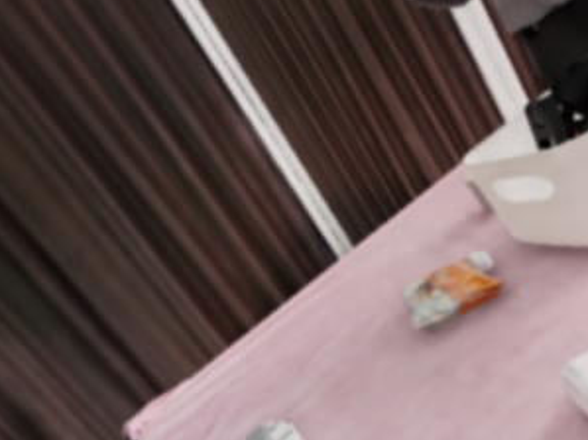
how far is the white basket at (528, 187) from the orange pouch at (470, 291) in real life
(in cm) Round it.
16 cm
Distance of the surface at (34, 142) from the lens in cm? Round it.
Its depth is about 79 cm.
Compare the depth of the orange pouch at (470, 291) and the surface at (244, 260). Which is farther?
I'd go with the surface at (244, 260).
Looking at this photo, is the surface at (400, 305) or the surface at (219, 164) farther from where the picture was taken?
The surface at (219, 164), I'd say.
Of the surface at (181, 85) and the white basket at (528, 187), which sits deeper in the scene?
The surface at (181, 85) is the more distant one.
